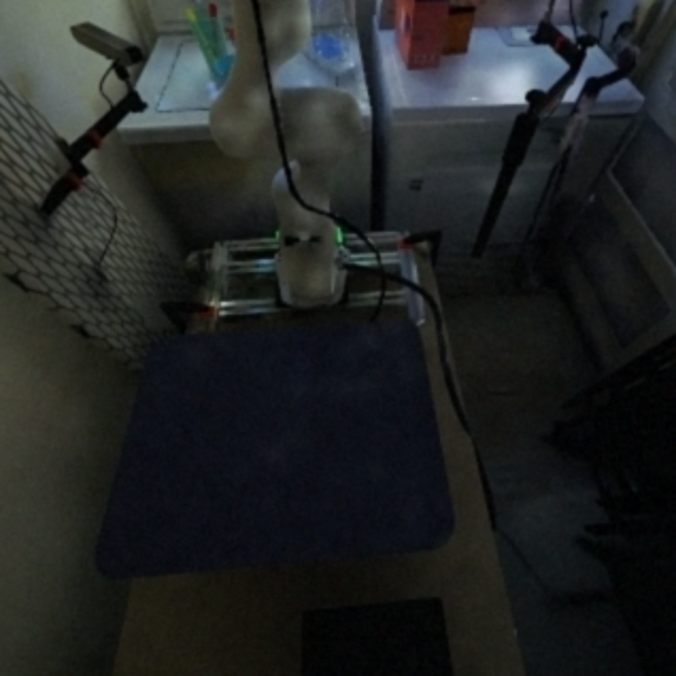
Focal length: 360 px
1. The green plastic cup at (213, 47) — depth in centimeters?
roughly 101.9 cm
2. How far from the camera would you say point (470, 507) is in centimeters?
roughly 65.0 cm
3. Estimate depth: point (575, 158). Use centimeters.
roughly 108.9 cm
4. Next: point (113, 245) or point (472, 194), which is closer to the camera?
point (113, 245)
5. what is distance of point (481, 479) to the camera
Use centimeters.
roughly 68.5 cm
